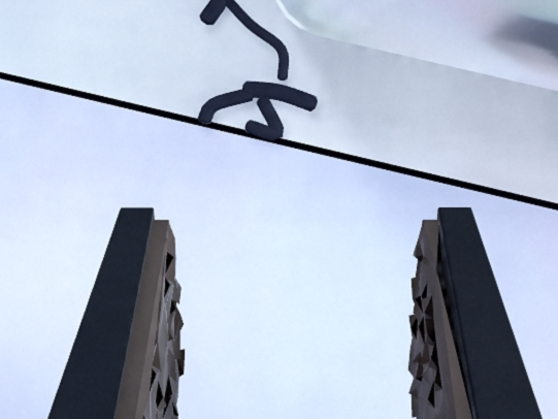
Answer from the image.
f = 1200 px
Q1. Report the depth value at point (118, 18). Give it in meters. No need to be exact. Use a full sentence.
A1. The depth at point (118, 18) is 0.28 m.

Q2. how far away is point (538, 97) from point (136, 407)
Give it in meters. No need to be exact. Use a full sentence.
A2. Between point (136, 407) and point (538, 97), the distance is 0.18 m.

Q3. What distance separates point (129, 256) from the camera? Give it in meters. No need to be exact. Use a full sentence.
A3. Measured from the camera, point (129, 256) is 0.14 m away.

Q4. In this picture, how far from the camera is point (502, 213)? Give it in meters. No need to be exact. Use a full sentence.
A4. The camera sees point (502, 213) at a depth of 0.27 m.

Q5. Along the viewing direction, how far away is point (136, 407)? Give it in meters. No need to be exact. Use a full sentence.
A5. Along the camera's viewing axis, point (136, 407) is 0.12 m out.

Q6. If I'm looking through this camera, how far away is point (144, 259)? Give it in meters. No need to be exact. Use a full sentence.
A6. Looking through the camera, point (144, 259) is about 0.14 m away.

